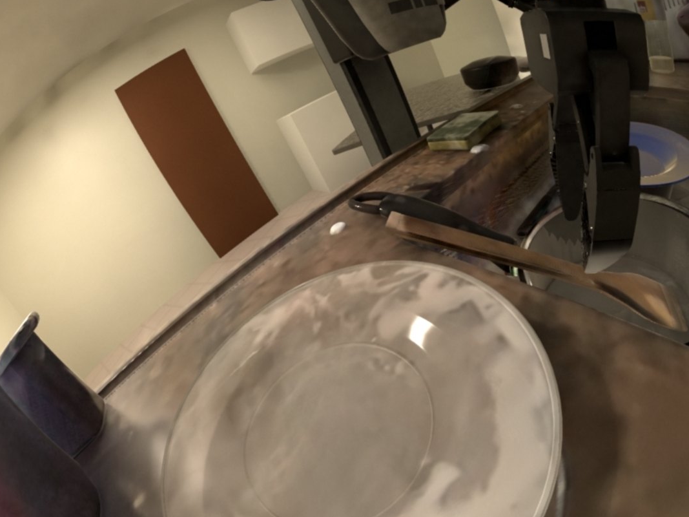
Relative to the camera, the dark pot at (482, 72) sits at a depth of 95.0 cm.
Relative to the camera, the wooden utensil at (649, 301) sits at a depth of 18.6 cm.
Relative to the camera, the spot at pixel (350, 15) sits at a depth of 47.0 cm.
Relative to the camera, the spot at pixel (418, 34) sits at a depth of 49.7 cm.
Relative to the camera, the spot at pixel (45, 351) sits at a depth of 22.1 cm.
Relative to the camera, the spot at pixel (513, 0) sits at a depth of 55.1 cm.
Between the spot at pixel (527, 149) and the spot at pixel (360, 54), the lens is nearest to the spot at pixel (527, 149).
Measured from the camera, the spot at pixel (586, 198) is 13.7 cm away.
